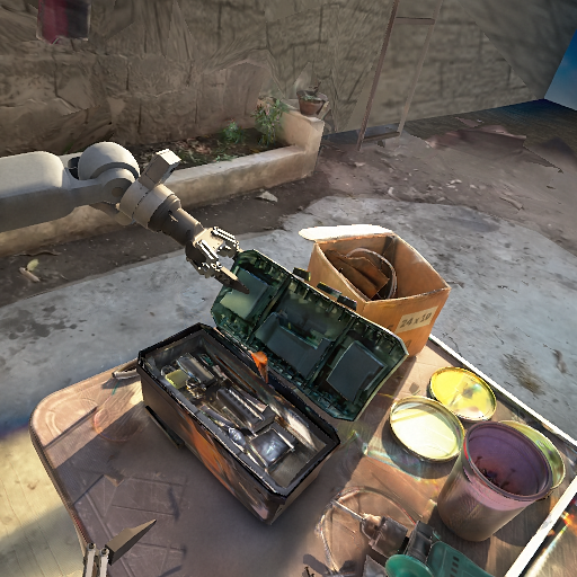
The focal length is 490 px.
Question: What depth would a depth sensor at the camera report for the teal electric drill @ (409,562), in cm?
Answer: 59.5 centimeters

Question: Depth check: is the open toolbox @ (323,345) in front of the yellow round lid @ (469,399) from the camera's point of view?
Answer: yes

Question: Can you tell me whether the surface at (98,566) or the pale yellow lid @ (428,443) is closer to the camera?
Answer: the surface at (98,566)

